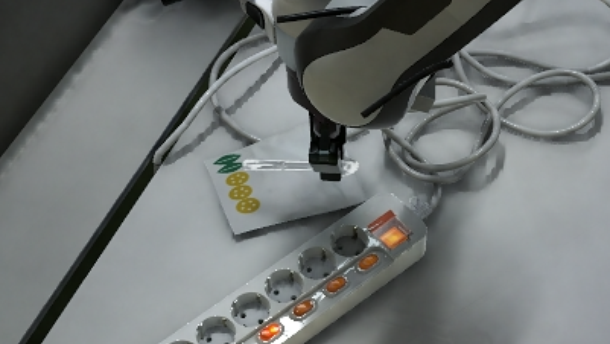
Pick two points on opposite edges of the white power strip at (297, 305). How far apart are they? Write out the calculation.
Physical size ~ 8.0 cm
Edge pixels: (271, 266), (317, 333)
Size in the image = sqrt((317 - 271)**2 + (333 - 266)**2) = 81 px
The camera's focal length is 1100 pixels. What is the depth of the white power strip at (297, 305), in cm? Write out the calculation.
Depth = focal length * physical size / size in the image = 1100 * 8.0 / 81 = 108.6 cm
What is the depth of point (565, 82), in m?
1.270
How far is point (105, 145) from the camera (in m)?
1.242
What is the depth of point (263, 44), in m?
1.328
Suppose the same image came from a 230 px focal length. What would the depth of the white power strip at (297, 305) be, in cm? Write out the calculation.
Depth = focal length * physical size / size in the image = 230 * 8.0 / 81 = 22.7 cm
